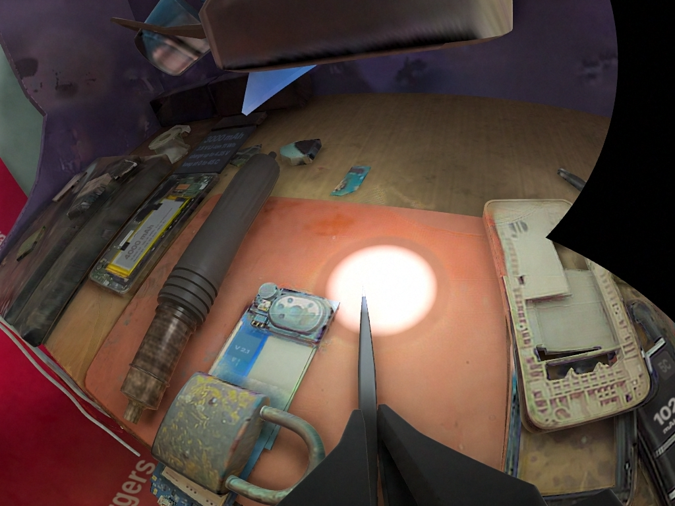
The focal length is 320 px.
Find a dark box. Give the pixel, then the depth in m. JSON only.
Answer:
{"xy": [189, 106], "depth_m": 0.433}

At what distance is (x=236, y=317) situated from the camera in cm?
17.6

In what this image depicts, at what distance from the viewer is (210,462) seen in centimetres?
10.3

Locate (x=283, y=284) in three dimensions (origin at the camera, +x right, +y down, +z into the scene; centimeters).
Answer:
(-3.2, 1.9, 18.7)

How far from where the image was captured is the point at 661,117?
1.0 centimetres

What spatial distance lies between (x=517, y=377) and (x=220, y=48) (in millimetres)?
161

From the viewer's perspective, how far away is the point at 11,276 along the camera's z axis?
0.219m

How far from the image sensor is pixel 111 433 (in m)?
0.273

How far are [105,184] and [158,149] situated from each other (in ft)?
0.293

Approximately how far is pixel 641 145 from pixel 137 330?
0.237 meters

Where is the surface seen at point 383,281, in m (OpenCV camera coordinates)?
(0.025, 0.016, 0.175)

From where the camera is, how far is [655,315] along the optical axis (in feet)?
0.366

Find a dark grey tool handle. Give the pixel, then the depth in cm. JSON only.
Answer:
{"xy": [231, 215], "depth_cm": 20.1}

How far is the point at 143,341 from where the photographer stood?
0.144 meters

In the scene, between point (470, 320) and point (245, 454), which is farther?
point (470, 320)

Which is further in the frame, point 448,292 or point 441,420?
point 448,292

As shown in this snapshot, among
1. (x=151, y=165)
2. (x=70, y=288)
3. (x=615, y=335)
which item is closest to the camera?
(x=615, y=335)

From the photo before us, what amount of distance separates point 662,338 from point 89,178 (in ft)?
1.863

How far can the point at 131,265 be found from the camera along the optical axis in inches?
8.73

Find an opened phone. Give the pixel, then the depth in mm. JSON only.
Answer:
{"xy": [142, 248], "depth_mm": 233}

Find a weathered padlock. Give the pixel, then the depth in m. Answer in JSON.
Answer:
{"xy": [212, 421], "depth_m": 0.115}
